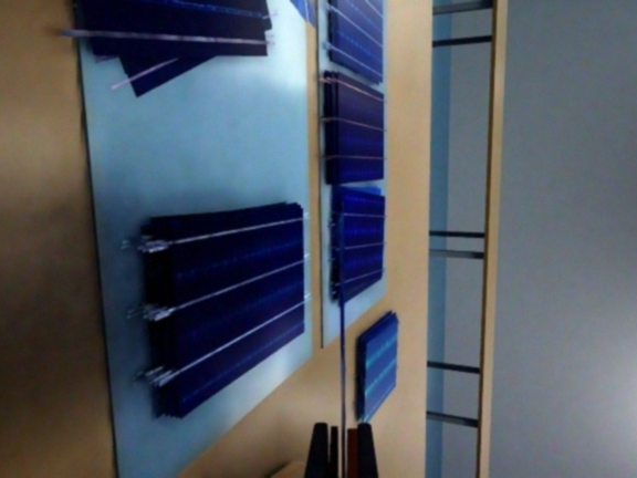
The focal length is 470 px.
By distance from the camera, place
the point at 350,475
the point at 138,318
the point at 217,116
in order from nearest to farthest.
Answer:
the point at 350,475
the point at 138,318
the point at 217,116

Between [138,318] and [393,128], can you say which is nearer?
[138,318]

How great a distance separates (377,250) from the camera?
2.010 ft

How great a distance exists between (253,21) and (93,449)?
0.283 m

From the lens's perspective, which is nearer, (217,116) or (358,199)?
(217,116)

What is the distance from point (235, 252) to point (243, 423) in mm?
140

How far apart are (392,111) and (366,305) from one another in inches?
11.65

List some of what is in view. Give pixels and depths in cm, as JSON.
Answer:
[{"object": "blue solar cells", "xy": [158, 276], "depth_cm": 26.2}, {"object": "pale blue-gray mat", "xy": [196, 142], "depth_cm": 29.3}]

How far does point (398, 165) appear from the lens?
2.460ft

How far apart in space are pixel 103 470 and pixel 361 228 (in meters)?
0.365

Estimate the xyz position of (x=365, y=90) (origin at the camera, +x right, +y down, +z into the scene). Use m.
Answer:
(0.055, -0.171, 0.535)

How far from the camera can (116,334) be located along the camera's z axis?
0.802 ft

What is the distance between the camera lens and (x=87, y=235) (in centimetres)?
23.0

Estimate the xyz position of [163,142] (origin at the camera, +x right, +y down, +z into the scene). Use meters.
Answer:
(-0.086, -0.054, 0.267)

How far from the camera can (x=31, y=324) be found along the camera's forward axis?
20.7 cm

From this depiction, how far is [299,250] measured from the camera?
15.67 inches

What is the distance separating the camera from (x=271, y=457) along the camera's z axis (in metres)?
0.405

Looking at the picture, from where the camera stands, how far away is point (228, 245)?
305 mm
